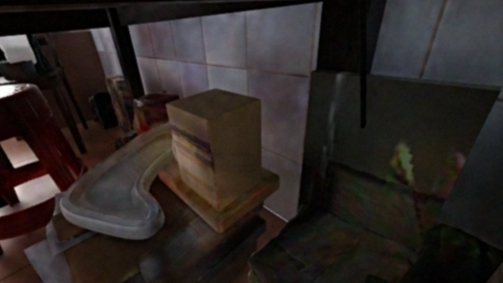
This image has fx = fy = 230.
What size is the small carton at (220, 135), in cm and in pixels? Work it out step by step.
Physical size ≈ 22.8 cm
Opposite edges: (210, 89), (234, 200)
Apparent size = √((234 - 210)² + (200 - 89)²) = 114 px
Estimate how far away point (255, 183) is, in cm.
48.2
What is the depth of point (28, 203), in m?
1.007
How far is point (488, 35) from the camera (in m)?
0.315
